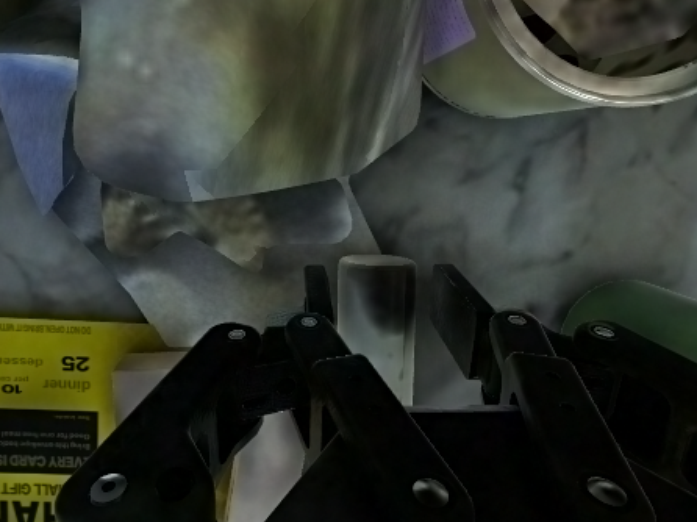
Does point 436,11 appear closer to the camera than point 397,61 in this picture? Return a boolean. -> false
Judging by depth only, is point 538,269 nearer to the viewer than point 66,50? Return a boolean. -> false
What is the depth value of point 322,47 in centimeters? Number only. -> 7.3
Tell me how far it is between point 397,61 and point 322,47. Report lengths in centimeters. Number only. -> 4.7
